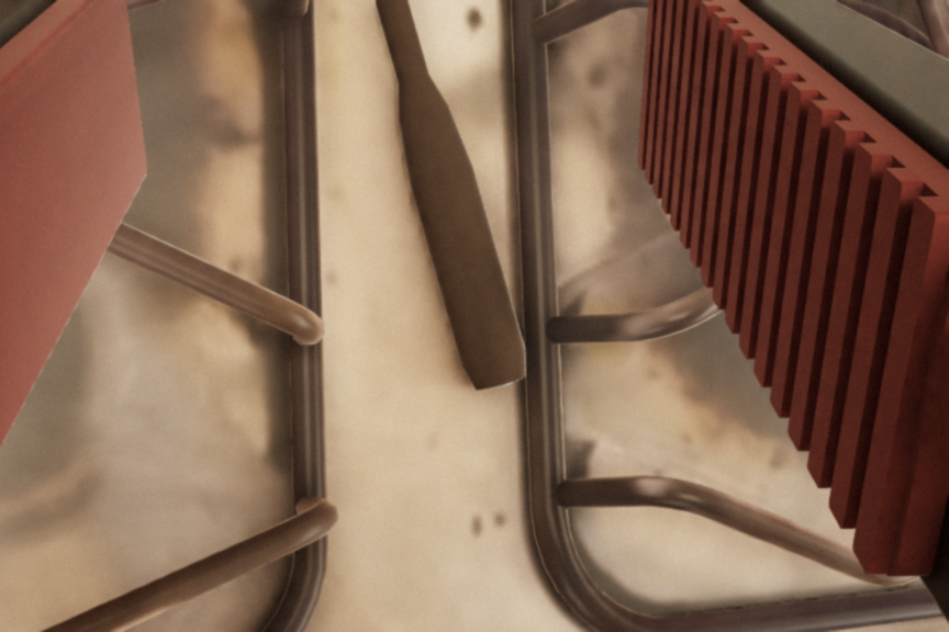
the dark burner grate at column 243, row 561 from fingertips, gripper axes: 1.0 in to the left, 4.0 in down, 1.9 in forward
remaining stroke from the jaw tips to the spot at pixel column 629, row 130: 6.7 in
the spot at pixel column 747, row 474 fingertip range: 8.4 in
the spot at pixel column 558, row 311 observed depth: 11.4 in
alignment offset from the gripper axis to the spot at pixel column 629, row 130: 2.4 in to the right, 2.4 in down
lateral correction for the spot at pixel column 558, row 311: Right
